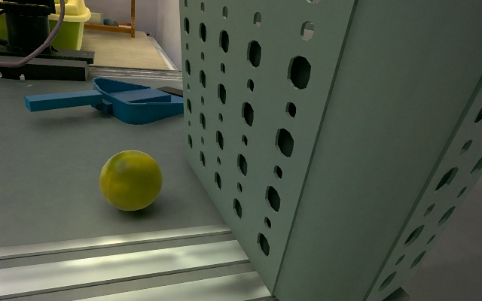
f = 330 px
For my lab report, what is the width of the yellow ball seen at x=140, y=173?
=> approx. 42 mm
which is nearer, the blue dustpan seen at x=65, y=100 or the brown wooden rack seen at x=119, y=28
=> the blue dustpan
